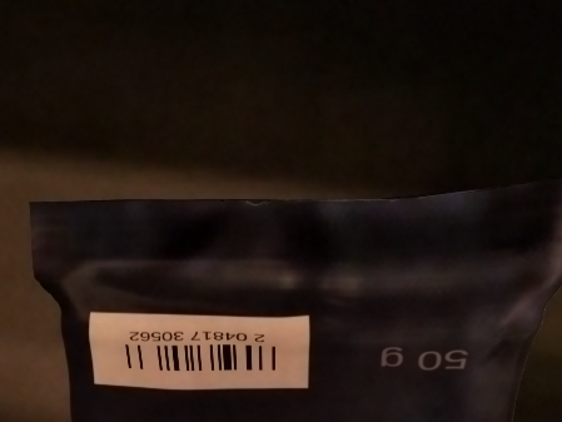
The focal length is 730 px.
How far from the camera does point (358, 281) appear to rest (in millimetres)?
90

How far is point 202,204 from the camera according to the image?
90mm

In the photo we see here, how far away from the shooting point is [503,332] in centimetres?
9.0

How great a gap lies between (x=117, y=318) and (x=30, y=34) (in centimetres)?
16.2

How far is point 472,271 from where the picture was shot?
0.299 feet

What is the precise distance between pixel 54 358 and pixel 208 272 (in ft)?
0.506

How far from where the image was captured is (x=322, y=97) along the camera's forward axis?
0.222m

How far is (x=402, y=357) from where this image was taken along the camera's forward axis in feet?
0.297

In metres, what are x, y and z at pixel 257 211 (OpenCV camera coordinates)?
(-0.003, 0.000, 0.091)

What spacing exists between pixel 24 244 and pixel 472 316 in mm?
171

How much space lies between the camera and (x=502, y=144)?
0.221 metres

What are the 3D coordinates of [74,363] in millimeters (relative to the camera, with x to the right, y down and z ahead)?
(-26, 19, 91)

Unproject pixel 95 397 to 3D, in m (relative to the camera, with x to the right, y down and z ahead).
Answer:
(-0.024, 0.024, 0.092)

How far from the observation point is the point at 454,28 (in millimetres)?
220

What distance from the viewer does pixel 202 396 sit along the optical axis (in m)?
0.091
